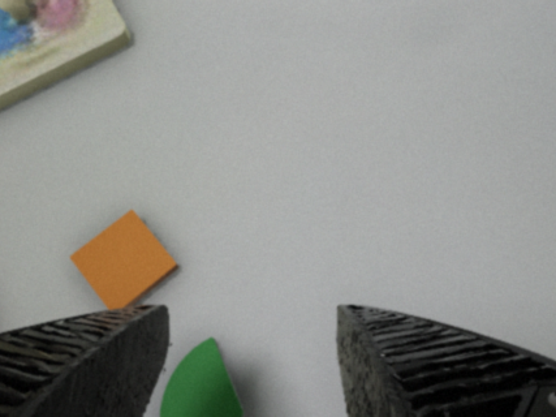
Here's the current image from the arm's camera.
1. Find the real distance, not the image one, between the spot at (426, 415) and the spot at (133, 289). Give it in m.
0.136 metres
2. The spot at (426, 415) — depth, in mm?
61 millimetres
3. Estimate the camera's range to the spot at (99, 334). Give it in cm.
8.9 centimetres
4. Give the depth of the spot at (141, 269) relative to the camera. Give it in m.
0.183 metres
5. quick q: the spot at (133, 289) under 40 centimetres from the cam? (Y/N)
Y
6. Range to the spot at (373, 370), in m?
0.075 metres
